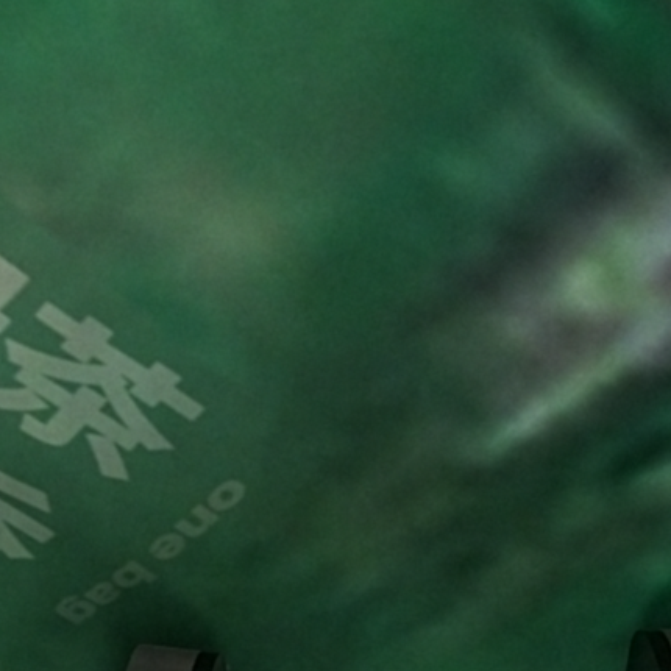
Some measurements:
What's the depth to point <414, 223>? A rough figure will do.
9 centimeters.
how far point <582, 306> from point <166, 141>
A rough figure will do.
3 centimeters.
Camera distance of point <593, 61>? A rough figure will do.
9 centimeters.
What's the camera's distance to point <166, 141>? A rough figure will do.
9 centimeters.
